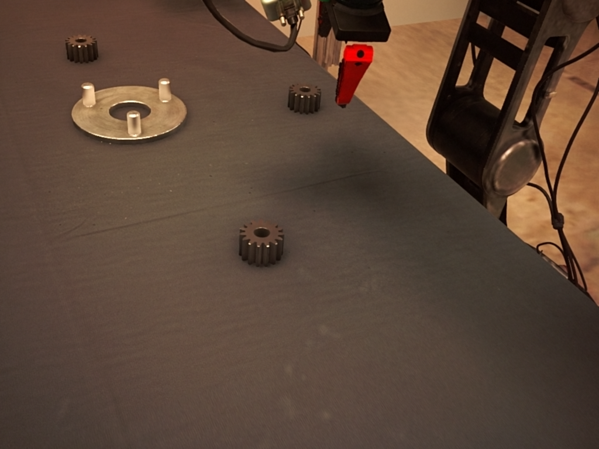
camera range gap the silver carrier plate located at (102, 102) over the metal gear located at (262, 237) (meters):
0.222
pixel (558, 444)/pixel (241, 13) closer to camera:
pixel (558, 444)
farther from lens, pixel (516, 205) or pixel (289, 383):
pixel (516, 205)
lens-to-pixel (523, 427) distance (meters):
0.536
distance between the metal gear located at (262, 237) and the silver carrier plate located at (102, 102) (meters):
0.348
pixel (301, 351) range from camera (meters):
0.580
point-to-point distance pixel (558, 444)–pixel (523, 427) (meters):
0.027
